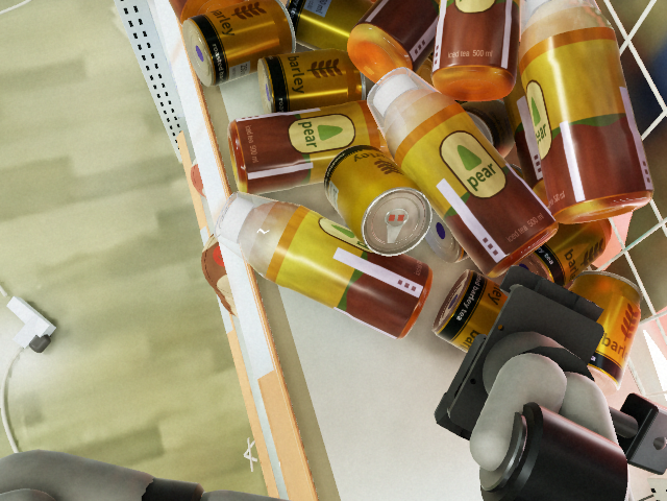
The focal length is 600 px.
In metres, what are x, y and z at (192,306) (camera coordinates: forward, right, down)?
(1.486, -0.349, 0.138)

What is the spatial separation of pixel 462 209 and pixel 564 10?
0.527ft

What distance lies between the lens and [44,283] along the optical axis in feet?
4.865

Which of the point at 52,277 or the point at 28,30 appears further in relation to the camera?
the point at 28,30

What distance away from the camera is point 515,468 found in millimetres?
281

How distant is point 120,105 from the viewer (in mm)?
1659

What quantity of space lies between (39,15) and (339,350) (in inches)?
65.70

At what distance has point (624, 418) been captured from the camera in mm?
377

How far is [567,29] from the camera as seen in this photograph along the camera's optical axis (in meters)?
0.432

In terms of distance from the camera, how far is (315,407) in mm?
514

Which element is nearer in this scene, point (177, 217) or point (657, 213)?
point (657, 213)

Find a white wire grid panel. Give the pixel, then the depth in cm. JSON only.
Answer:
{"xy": [650, 231], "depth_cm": 47.7}

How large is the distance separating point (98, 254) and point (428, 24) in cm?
122.0

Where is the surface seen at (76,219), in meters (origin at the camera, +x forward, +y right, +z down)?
(1.542, -0.659, -0.079)

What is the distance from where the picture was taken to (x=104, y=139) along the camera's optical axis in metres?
1.622

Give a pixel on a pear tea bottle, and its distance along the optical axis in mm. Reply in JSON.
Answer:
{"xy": [578, 89], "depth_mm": 426}

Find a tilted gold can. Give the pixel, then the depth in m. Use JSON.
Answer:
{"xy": [370, 211], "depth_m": 0.467}

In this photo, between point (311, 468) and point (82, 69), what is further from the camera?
point (82, 69)

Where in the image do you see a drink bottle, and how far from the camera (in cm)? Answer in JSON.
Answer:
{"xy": [295, 239], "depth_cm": 48.9}

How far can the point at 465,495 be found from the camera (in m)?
0.505

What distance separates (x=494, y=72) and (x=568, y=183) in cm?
10.6
